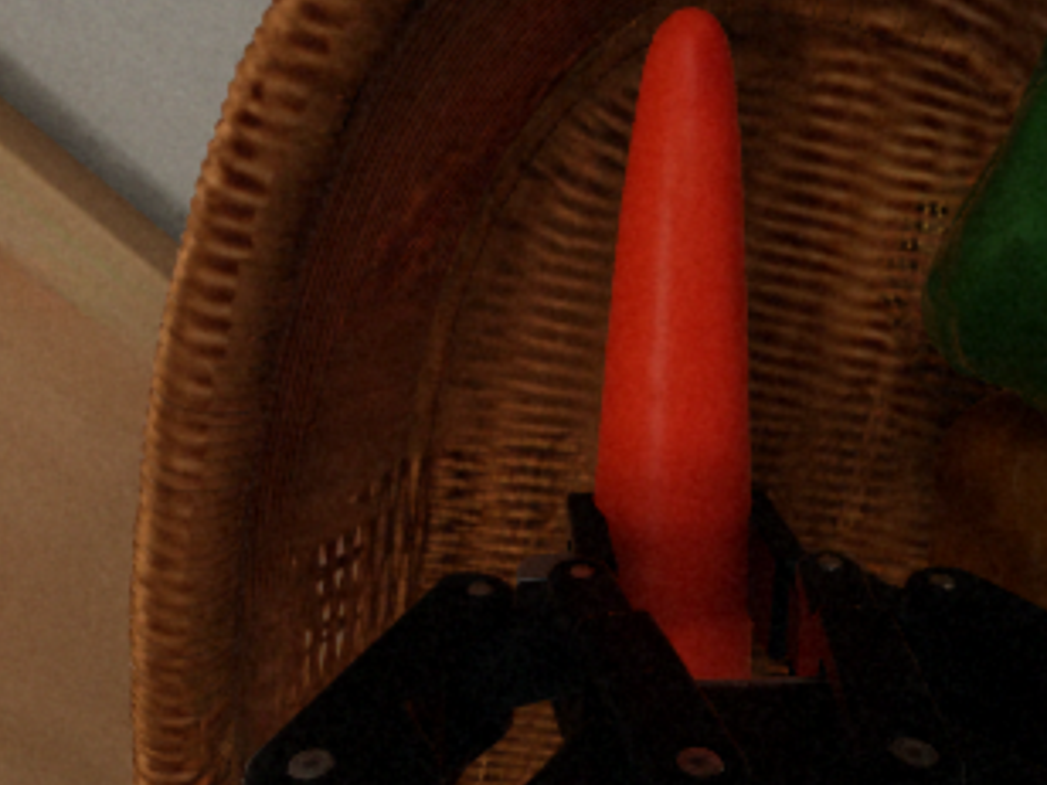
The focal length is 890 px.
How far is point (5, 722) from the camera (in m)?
0.284
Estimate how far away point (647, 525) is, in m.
0.182
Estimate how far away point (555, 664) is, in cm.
15.6
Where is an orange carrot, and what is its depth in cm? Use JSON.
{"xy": [688, 409], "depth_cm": 17.5}
